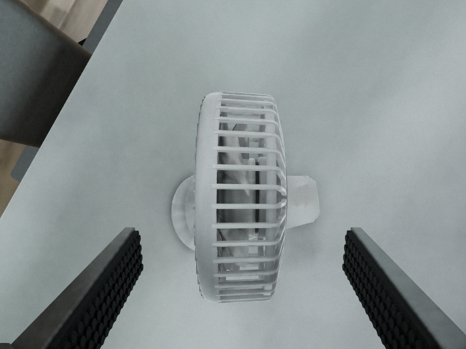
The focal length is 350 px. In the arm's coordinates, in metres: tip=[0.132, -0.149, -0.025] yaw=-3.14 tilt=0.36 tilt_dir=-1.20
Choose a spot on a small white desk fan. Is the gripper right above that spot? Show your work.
Small white desk fan: at (239, 213)
Spot straight below the gripper: (251, 229)
Error right in the picture ≈ -0.006 m
Error up in the picture ≈ 0.010 m
Picture right, in the arm's axes = (cos(yaw), sin(yaw)) = (cos(-3.14), sin(-3.14)) = (-1.000, -0.002)
Picture up, in the arm's axes = (-sin(yaw), cos(yaw)) = (0.002, -1.000)
Move = error right × picture right + error up × picture up = -0.006 × (-1.000, -0.002) + 0.010 × (0.002, -1.000) = (0.006, -0.010) m
Target = tip + move = (0.132, -0.149) + (0.006, -0.010) = (0.138, -0.159) m
Distance to move = √(0.006² + (-0.010)²) = 0.012 m
Lined up (within 0.02 m)? 0.012 < 0.02, so yes
